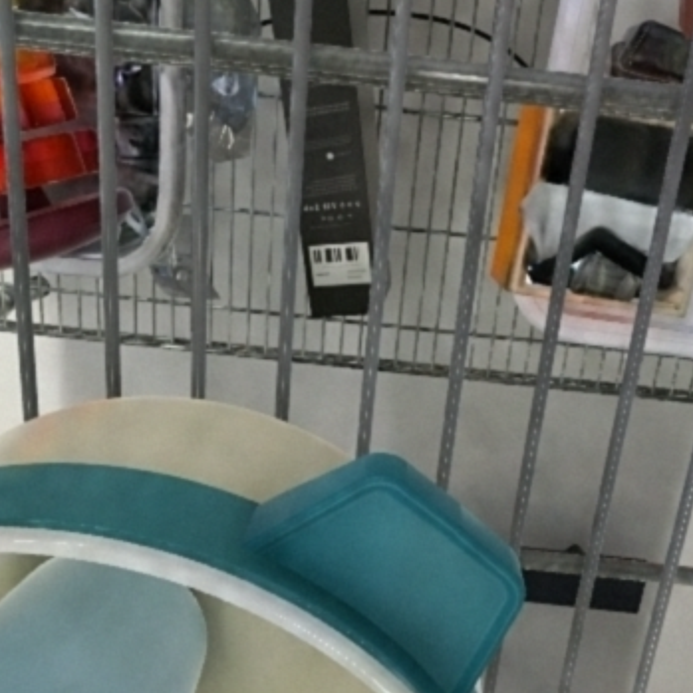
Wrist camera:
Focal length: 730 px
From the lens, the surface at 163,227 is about 62.6 cm away.
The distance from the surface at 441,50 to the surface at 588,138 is 72.1 cm.
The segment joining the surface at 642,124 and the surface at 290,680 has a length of 43.8 cm.
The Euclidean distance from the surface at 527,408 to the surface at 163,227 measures 51.3 cm.
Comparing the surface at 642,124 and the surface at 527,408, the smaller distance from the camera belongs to the surface at 642,124.
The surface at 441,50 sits 80.8 cm from the camera.
